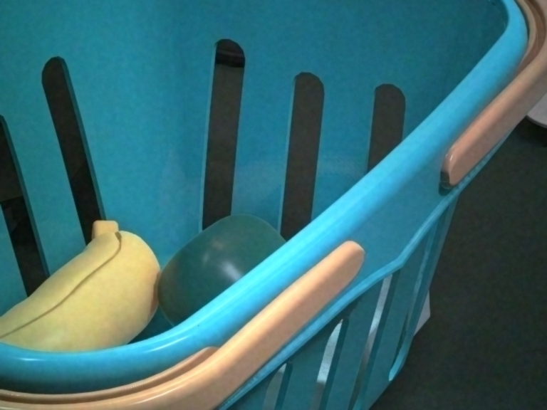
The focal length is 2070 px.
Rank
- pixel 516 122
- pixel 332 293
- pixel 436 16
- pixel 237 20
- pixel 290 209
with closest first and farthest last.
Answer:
pixel 332 293
pixel 516 122
pixel 436 16
pixel 237 20
pixel 290 209

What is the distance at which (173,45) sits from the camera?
70.2 cm

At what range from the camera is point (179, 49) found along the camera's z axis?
702 millimetres

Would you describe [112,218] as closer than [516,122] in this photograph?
No

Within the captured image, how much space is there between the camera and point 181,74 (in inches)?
27.74

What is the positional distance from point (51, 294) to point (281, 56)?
109 mm

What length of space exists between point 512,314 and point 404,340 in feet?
0.196

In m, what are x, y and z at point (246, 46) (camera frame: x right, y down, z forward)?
(-0.009, -0.053, 0.689)

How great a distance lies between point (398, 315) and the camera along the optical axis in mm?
633

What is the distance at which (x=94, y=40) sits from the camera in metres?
0.697

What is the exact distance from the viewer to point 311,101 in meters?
0.835

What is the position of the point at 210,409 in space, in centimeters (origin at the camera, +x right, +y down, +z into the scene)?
(-1.5, 4.7, 47.9)

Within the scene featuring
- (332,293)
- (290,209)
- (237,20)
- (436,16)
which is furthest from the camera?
(290,209)

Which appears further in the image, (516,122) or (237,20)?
(237,20)

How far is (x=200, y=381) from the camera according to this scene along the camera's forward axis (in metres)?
0.473

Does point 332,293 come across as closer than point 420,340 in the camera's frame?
Yes

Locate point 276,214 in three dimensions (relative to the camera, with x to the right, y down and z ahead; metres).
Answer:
(0.001, 0.003, 0.703)

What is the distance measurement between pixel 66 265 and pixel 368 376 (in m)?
0.110

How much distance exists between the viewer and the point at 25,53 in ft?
2.208

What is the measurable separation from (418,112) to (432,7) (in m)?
0.035

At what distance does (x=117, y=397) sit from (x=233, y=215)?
0.226 metres

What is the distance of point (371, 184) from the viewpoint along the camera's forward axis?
534 millimetres

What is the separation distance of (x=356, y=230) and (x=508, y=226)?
0.785 ft
